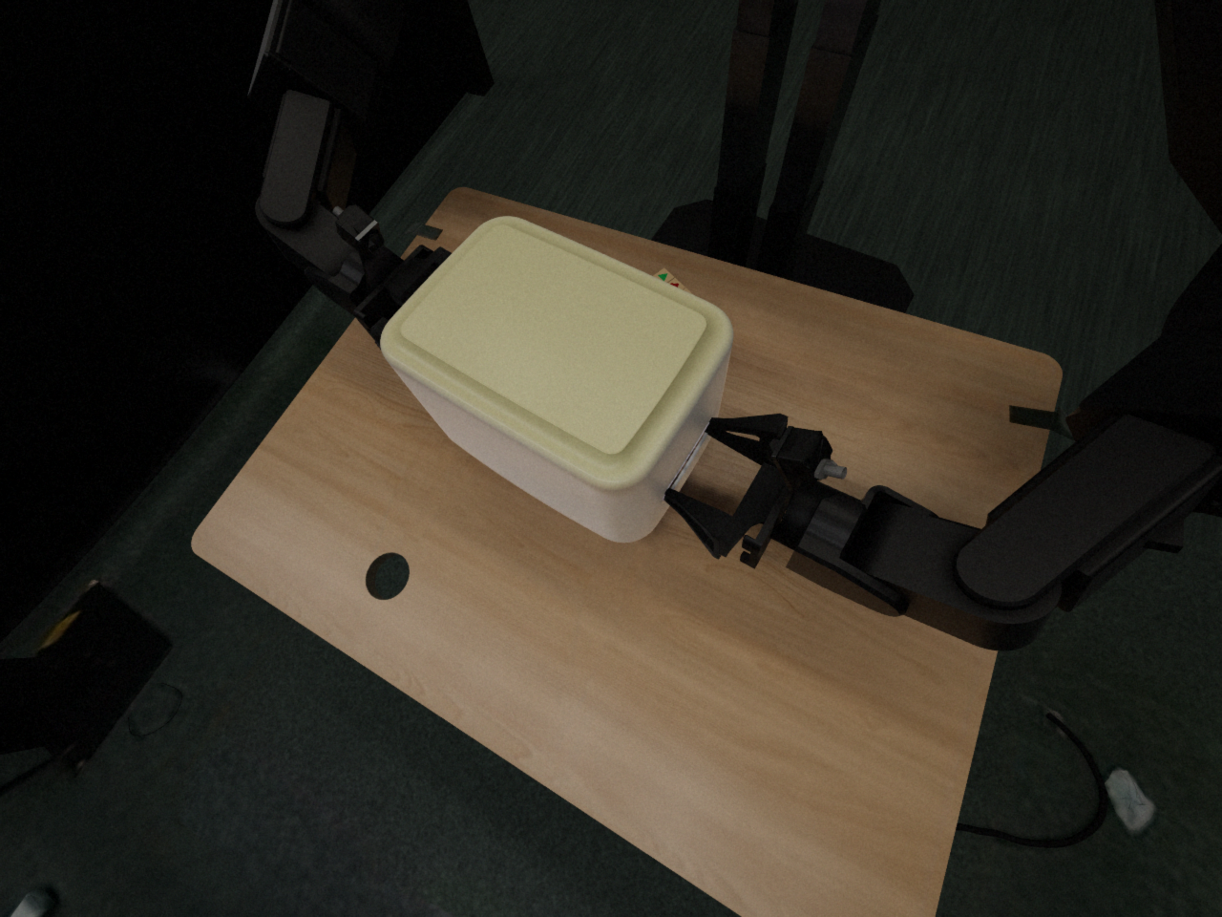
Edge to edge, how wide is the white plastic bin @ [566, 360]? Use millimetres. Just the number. 267
